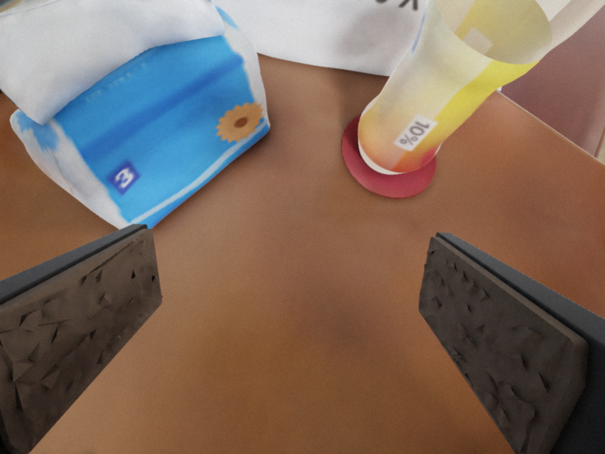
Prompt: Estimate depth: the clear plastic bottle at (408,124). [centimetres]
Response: 18.6cm

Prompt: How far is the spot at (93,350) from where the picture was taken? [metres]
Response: 0.058m

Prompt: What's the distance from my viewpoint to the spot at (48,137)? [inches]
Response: 5.2in

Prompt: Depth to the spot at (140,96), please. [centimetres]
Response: 15.1cm

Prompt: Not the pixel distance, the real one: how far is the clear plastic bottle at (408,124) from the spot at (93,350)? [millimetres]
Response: 196mm

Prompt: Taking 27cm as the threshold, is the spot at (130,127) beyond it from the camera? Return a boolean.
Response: false

